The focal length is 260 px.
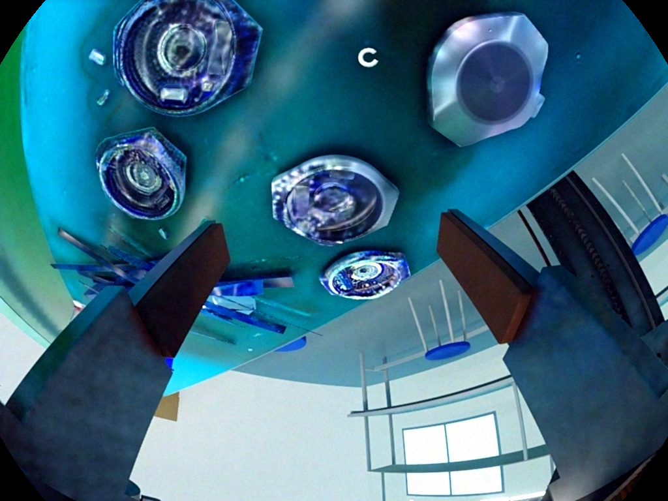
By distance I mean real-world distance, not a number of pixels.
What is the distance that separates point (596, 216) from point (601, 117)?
438 millimetres

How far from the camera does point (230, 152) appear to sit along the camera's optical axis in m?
0.099

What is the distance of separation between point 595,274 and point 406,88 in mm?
513

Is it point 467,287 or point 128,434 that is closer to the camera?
point 128,434

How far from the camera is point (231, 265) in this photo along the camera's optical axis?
0.162m

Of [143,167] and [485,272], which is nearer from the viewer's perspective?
[485,272]

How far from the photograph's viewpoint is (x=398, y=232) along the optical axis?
0.142 meters

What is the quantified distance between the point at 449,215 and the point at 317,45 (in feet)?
0.232

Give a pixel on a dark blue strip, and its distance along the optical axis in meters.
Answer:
(277, 327), 0.234 meters

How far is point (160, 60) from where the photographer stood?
2.42 inches

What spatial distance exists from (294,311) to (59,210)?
0.672 ft

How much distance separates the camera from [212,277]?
0.242ft

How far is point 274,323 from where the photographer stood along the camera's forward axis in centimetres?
23.1

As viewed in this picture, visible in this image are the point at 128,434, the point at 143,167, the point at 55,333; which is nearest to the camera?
the point at 128,434

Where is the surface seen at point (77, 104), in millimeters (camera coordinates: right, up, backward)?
(-115, 66, -64)

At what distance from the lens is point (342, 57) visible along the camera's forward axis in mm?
71

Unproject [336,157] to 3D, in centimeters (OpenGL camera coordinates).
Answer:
(0.1, 3.5, -9.6)

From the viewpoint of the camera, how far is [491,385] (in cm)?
143.8
